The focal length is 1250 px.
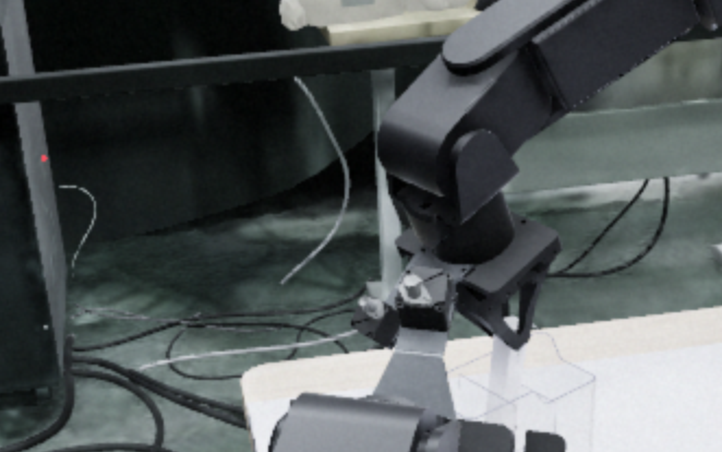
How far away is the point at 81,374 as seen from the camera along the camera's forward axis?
2.354m

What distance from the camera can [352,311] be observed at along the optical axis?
8.430 ft

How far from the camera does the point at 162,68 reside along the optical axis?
1652mm

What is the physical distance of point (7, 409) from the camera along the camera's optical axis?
228.0 centimetres

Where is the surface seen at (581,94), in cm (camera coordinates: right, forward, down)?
(14.0, 81.8, -8.4)

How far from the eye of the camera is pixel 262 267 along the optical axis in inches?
109.84

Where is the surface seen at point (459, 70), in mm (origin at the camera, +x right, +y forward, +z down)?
(61, 793, -97)

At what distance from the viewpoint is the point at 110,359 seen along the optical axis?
2437 mm

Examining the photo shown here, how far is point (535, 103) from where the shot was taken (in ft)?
2.664

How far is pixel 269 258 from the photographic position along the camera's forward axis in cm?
283.1

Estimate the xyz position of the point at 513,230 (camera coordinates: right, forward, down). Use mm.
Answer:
(101, 847, 3)

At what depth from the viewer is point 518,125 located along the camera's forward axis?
0.808 metres
